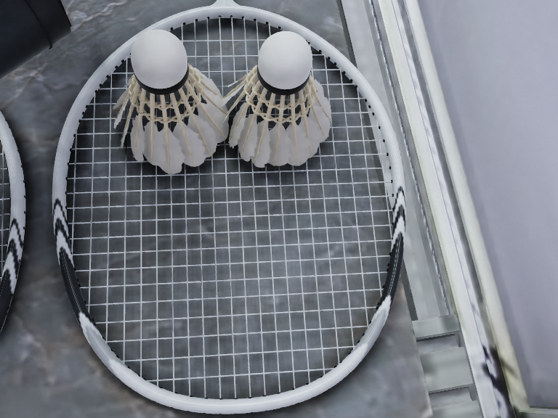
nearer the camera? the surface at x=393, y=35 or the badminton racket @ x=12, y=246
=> the badminton racket @ x=12, y=246
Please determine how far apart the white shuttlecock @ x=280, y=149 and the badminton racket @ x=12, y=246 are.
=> approximately 15.3 cm
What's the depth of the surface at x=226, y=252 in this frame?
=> approximately 32.8 cm
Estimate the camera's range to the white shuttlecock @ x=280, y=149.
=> approximately 32.4 cm
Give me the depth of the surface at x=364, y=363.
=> approximately 31.6 cm
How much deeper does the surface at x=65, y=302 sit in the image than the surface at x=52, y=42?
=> approximately 5.4 cm
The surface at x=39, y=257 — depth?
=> approximately 31.9 cm
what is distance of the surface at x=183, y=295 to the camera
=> approximately 31.9 cm
